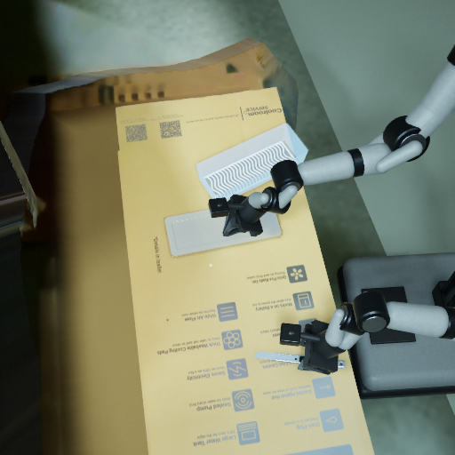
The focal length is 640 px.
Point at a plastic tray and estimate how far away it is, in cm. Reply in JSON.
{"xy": [275, 134], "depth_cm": 171.9}
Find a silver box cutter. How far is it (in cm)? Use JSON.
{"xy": [272, 356], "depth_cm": 145.3}
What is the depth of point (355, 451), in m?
1.35
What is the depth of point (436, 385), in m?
2.08
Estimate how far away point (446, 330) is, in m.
1.24
